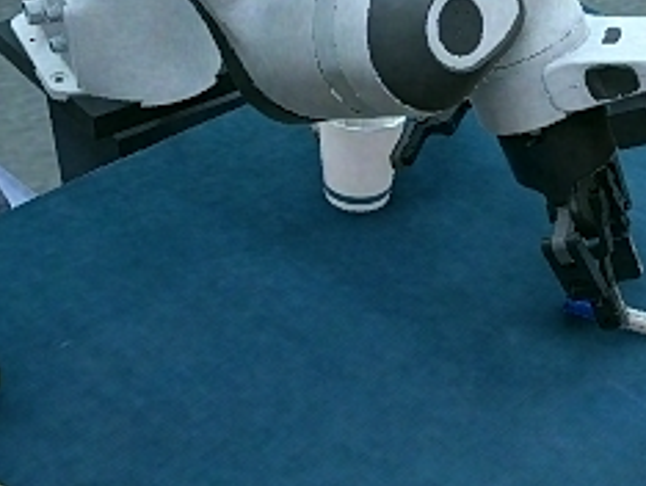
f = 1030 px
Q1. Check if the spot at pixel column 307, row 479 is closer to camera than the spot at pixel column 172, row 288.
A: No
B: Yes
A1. B

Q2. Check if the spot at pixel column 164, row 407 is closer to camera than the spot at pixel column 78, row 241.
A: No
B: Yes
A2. B

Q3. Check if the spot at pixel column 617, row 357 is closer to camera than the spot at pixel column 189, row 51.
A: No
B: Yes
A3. B

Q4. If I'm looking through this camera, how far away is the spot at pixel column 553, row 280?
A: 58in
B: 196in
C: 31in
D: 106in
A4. C

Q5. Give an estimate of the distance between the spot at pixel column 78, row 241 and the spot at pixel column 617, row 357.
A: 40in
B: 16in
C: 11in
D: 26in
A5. B

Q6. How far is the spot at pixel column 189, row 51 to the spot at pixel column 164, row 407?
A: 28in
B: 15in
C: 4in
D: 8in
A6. B

